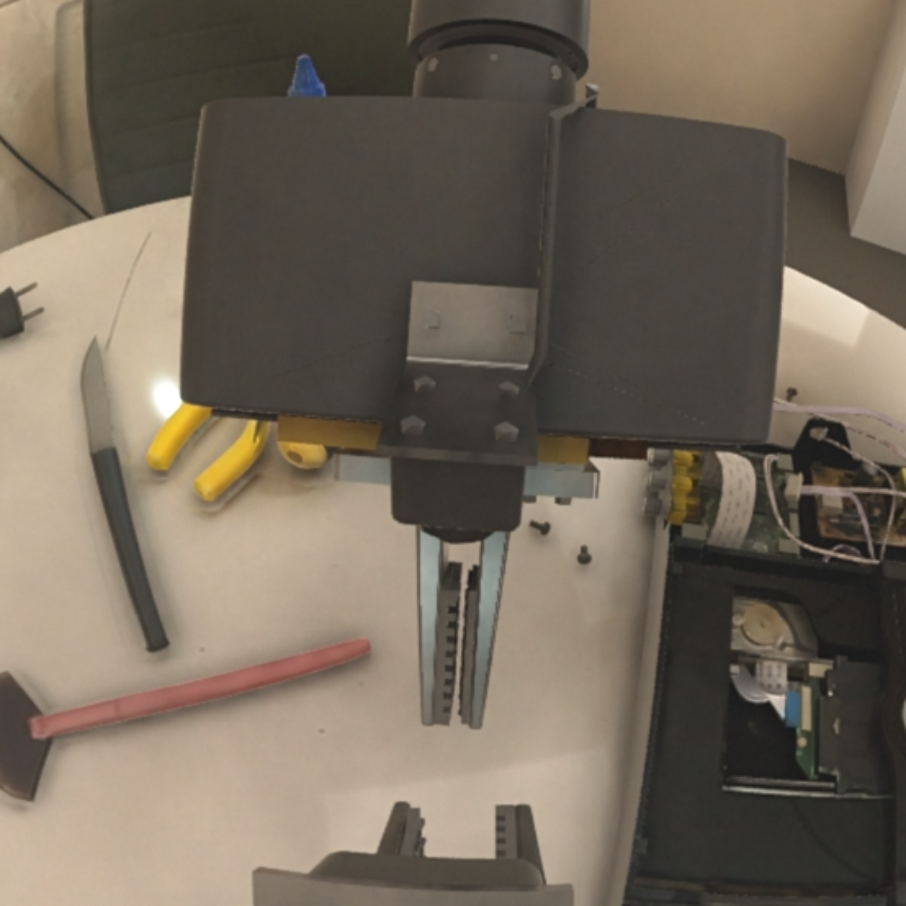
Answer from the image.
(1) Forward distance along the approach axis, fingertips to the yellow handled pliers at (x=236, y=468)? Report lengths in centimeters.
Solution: 17.0cm
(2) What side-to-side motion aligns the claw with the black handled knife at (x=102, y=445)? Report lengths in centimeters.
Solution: left by 19.2cm
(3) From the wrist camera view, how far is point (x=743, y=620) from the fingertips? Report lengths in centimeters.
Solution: 15.9cm
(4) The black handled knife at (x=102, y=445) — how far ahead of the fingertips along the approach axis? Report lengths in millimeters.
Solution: 180mm
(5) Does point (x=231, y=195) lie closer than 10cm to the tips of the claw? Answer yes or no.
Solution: no
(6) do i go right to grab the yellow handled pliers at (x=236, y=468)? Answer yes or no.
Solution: no
